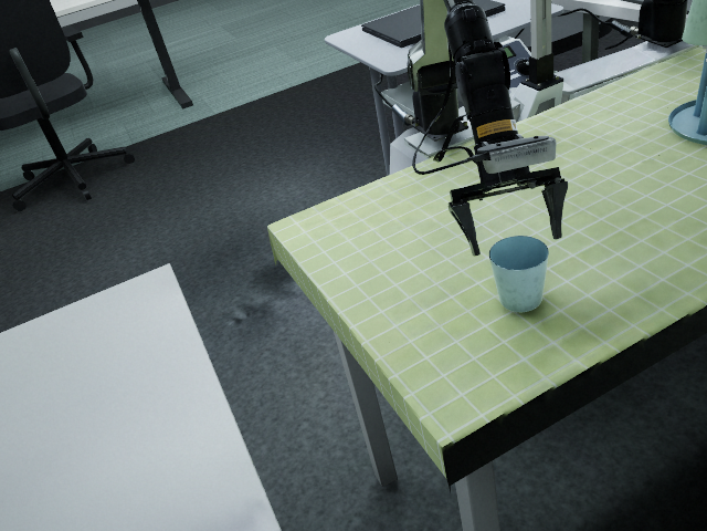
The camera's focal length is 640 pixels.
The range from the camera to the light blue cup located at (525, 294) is 0.83m.
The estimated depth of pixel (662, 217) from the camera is 0.97m.
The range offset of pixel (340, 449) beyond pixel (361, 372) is 0.34m.
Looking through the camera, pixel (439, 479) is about 1.54m away.
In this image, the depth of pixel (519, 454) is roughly 1.55m.
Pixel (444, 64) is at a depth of 1.18m.
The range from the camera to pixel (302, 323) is 2.10m.
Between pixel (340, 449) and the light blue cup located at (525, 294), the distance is 0.97m.
